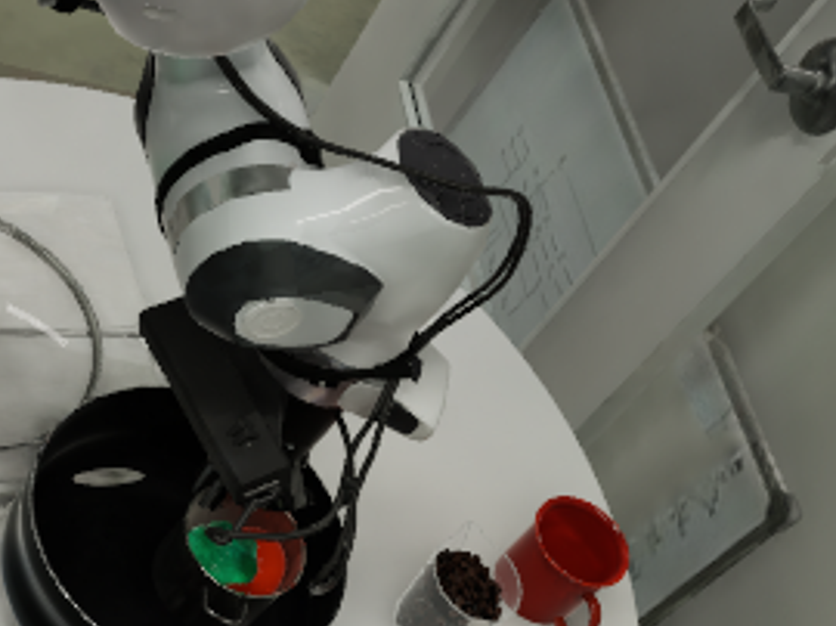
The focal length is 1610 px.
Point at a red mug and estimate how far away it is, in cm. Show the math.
Location: (586, 562)
Endpoints: (535, 622), (593, 505)
Size in pixels = sqrt((593 - 535)^2 + (622 - 505)^2) = 131 px
Physical size: about 11.2 cm
Depth = focal length * physical size / size in pixels = 1610 * 11.2 / 131 = 137.6 cm
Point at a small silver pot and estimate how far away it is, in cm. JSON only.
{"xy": [205, 602], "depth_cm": 109.8}
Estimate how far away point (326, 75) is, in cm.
281.6
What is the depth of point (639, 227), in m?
1.824
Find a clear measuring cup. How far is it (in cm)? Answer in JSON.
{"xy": [413, 618], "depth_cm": 129.4}
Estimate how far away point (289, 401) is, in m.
1.009
